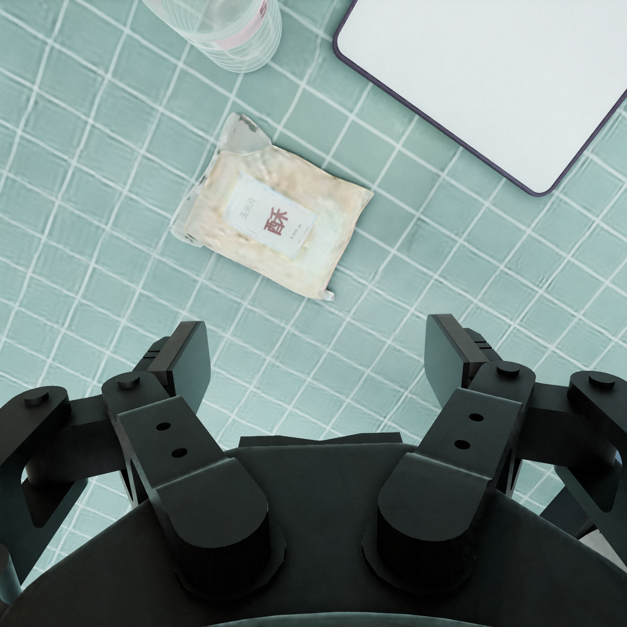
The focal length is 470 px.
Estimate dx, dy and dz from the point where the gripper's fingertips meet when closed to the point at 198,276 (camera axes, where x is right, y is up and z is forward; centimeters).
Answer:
(-10.9, 4.5, 28.1)

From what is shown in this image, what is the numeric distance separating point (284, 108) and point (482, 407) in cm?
35.9

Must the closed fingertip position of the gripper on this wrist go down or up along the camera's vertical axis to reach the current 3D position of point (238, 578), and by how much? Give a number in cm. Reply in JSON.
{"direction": "down", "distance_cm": 2.3}

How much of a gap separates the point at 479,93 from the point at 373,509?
0.389m

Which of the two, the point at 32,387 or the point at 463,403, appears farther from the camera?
the point at 32,387

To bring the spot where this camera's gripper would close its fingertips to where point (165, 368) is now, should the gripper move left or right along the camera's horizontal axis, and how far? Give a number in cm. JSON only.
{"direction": "left", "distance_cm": 3.8}

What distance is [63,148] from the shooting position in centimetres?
39.8

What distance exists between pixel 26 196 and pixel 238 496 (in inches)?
17.45

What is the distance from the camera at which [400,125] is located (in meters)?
0.391

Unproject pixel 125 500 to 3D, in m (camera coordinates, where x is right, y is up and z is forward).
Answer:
(-0.211, -0.210, 0.526)

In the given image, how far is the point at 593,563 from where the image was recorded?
0.062m

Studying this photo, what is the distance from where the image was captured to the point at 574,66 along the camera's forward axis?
0.370 m

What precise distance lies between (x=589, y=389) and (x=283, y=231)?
315mm

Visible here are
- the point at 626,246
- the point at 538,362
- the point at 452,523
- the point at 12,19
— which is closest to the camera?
the point at 452,523

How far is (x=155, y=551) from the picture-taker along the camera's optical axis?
0.214 ft

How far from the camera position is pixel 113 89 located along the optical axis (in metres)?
0.382

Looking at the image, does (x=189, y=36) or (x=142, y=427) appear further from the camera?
(x=189, y=36)

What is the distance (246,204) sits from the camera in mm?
381

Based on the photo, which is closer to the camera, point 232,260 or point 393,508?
point 393,508

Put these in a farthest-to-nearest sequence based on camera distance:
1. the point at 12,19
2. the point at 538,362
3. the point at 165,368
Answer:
1. the point at 538,362
2. the point at 12,19
3. the point at 165,368

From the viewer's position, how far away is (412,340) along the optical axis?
0.459 m

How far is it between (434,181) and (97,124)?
0.289 meters

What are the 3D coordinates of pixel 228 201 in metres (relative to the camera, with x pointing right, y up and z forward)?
(-0.070, 0.091, 0.383)

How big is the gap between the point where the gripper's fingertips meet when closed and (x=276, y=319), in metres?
0.298

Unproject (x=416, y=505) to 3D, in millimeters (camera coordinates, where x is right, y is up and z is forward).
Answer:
(13, -25, 60)

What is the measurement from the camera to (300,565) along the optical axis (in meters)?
0.062
